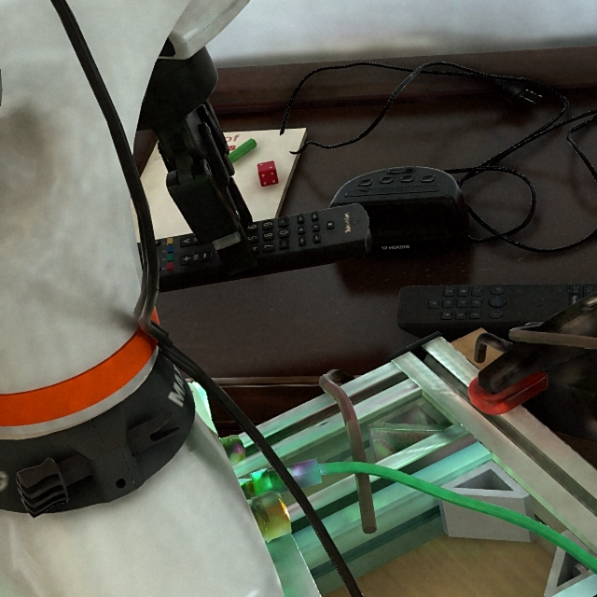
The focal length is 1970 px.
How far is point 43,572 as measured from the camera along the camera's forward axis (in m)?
0.899

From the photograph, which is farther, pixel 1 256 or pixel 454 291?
pixel 454 291

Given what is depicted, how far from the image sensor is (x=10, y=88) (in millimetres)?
810

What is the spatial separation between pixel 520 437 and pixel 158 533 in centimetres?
26.6

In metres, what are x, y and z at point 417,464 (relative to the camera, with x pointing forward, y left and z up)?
(1.070, -0.065, -0.090)

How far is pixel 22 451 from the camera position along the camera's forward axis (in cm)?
89.5

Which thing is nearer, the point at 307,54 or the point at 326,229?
the point at 326,229

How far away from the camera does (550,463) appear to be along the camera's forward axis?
1.063m

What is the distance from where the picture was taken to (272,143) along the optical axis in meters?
1.559

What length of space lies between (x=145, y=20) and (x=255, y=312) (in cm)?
56.7

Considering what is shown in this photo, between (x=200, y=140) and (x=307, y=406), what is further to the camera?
(x=200, y=140)

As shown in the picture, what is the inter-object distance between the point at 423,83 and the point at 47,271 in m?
0.775

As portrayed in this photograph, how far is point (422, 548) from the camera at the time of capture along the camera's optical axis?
1070mm

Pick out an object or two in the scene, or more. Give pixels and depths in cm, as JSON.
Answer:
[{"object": "black cable", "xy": [515, 89], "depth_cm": 154.2}, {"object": "die", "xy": [269, 175], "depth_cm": 150.2}]

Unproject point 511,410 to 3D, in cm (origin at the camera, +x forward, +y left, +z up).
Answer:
(109.3, -11.8, -6.2)

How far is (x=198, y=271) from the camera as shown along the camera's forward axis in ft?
4.321

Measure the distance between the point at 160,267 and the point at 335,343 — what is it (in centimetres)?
13.0

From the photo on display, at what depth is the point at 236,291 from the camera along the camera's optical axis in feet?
4.632
